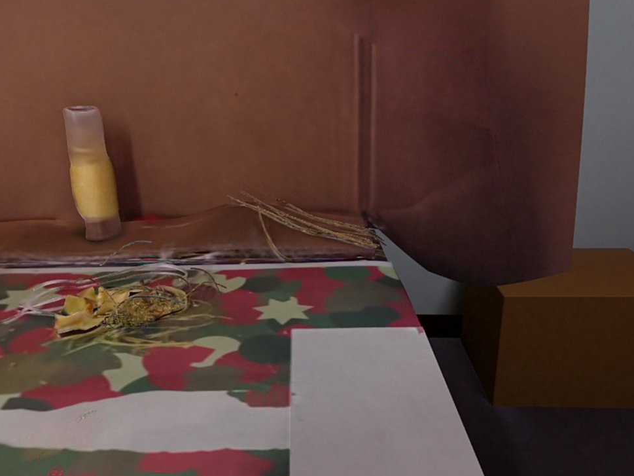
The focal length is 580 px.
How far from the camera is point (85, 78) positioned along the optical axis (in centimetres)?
54.1

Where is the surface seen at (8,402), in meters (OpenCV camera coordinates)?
(-0.162, 0.086, 0.294)

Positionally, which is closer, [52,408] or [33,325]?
[52,408]

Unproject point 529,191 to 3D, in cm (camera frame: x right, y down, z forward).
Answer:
(17.9, -3.9, 50.2)

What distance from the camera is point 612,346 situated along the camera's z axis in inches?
59.64

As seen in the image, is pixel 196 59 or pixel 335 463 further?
pixel 196 59

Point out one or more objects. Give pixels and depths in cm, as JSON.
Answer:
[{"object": "yellow cylinder", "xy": [100, 216], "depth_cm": 51.3}]

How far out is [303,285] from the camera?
0.447 metres

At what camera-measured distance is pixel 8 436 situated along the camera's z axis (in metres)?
0.267

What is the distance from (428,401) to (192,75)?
0.394 m

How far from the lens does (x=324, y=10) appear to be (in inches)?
21.32

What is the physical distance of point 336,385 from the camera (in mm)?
311

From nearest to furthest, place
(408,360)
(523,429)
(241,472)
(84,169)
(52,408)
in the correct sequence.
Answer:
(241,472) → (52,408) → (408,360) → (84,169) → (523,429)

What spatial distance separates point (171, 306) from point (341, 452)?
6.93 inches

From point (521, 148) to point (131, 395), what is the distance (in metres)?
0.366

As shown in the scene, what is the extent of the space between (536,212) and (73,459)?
404 millimetres

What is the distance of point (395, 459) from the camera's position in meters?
0.255

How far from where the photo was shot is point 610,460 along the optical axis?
1371mm
